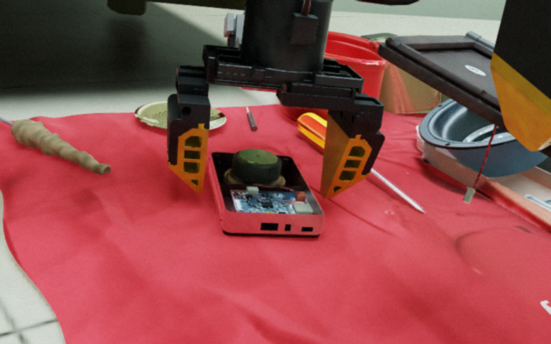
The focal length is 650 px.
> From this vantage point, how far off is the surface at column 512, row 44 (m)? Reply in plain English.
The distance between the lens and the surface at column 512, row 44 is 0.215 m.
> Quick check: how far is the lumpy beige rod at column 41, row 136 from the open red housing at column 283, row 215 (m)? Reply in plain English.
The distance of the lumpy beige rod at column 41, row 136 from the open red housing at column 283, row 215 is about 0.212 m.
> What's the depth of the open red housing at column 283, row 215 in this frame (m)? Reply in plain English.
The open red housing at column 283, row 215 is at a depth of 0.427 m.
